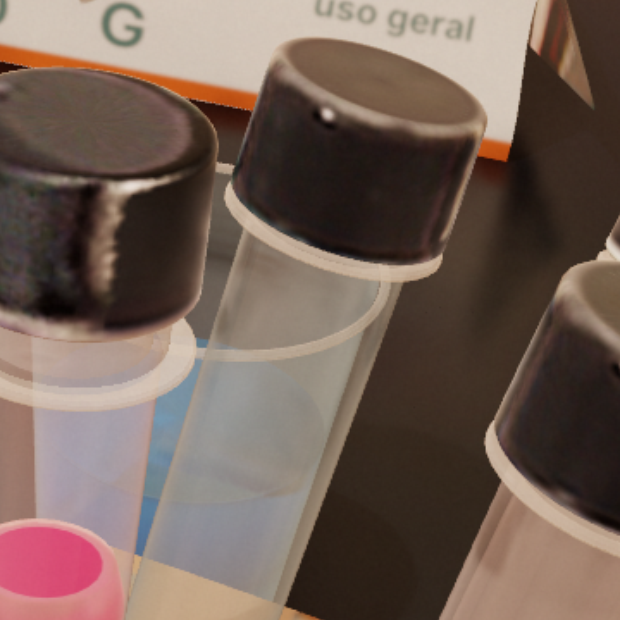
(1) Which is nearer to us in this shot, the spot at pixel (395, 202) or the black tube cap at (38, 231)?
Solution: the black tube cap at (38, 231)
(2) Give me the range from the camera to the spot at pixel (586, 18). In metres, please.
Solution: 0.777 meters
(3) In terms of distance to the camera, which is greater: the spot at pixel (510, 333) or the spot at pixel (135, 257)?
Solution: the spot at pixel (510, 333)
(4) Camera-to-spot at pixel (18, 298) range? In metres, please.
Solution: 0.263 meters
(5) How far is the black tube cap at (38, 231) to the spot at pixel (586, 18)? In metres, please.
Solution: 0.538 meters
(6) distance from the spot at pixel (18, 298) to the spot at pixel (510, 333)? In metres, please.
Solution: 0.352 meters
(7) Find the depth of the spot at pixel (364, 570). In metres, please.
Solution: 0.513 meters
